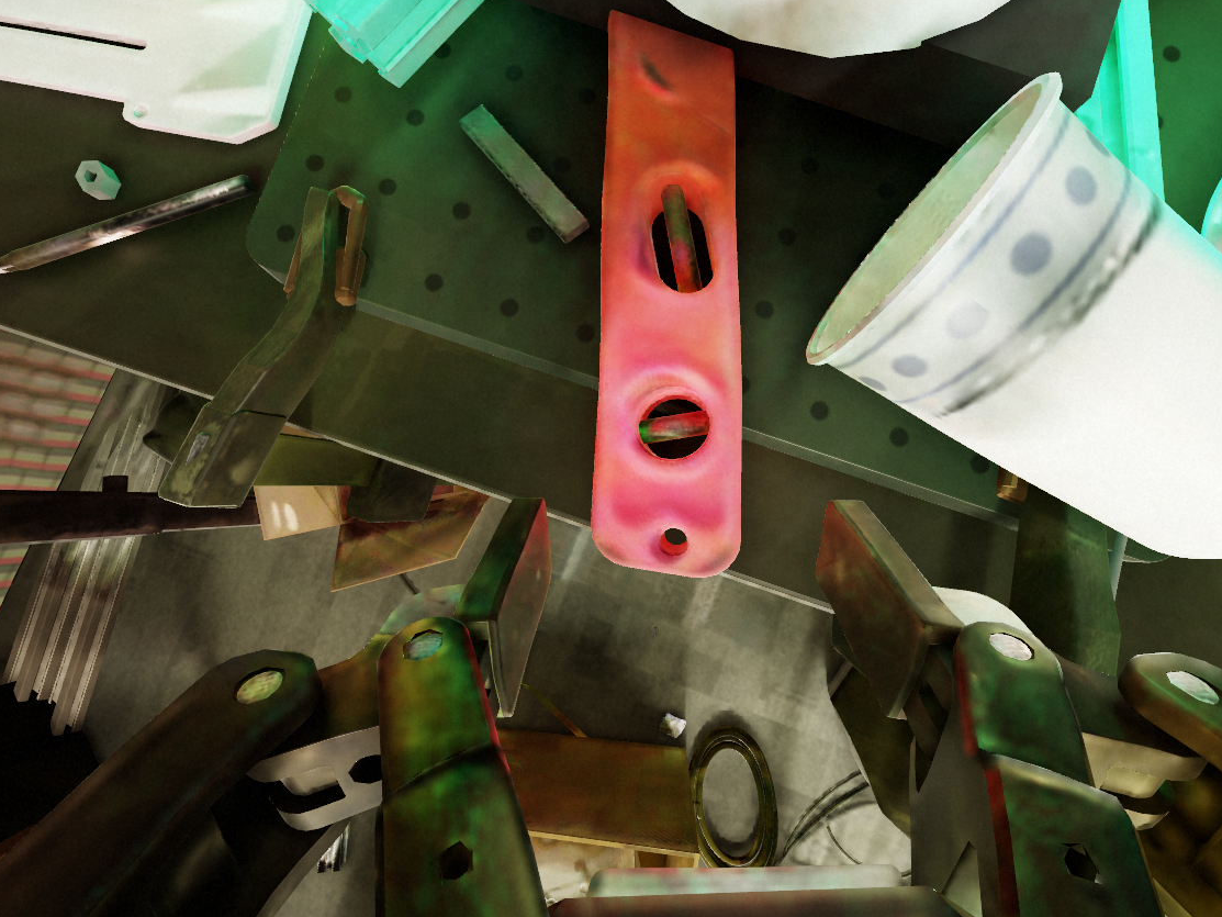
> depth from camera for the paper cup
3.4in
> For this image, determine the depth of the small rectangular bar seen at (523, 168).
6.0in
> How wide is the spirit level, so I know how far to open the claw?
1.5in
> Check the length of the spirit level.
6.1in
